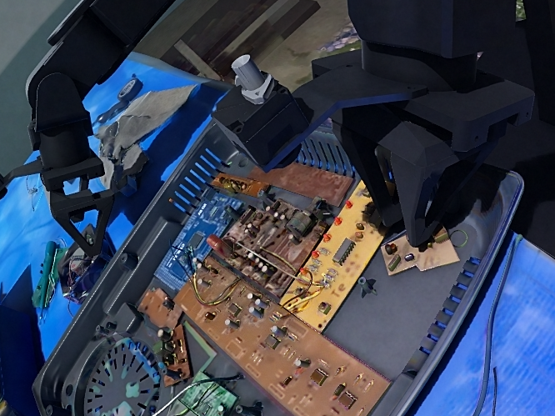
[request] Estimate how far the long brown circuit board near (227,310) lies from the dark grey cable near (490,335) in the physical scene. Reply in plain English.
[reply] The dark grey cable near (490,335) and the long brown circuit board near (227,310) are 189 millimetres apart.
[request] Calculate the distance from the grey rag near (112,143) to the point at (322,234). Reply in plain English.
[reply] Measured point to point, the grey rag near (112,143) and the point at (322,234) are 442 millimetres apart.
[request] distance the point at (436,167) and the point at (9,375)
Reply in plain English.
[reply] A straight line from the point at (436,167) to the point at (9,375) would be 481 millimetres long.
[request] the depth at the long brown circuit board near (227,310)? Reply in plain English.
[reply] The long brown circuit board near (227,310) sits 300 millimetres from the camera.
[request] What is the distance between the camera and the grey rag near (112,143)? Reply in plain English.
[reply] The grey rag near (112,143) appears at a camera distance of 605 millimetres.
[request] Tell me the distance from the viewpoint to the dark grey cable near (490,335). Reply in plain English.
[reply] In this image, the depth of the dark grey cable near (490,335) is roughly 204 millimetres.
